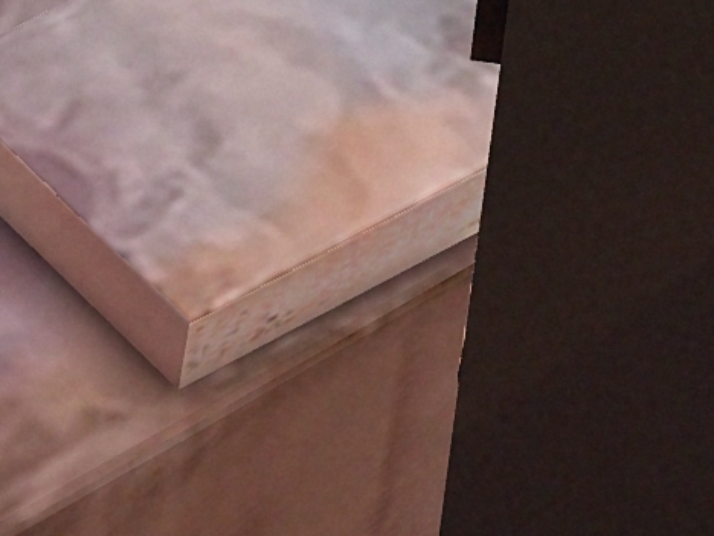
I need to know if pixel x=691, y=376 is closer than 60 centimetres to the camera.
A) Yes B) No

A

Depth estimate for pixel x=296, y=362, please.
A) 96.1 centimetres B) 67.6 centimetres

B

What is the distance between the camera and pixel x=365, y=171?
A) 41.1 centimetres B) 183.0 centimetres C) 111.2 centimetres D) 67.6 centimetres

D

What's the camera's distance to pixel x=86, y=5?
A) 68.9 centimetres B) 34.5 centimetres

A

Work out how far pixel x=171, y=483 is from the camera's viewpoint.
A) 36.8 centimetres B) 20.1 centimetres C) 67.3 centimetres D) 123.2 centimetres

C

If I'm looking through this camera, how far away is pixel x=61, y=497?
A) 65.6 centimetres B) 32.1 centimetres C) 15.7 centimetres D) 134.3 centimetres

A

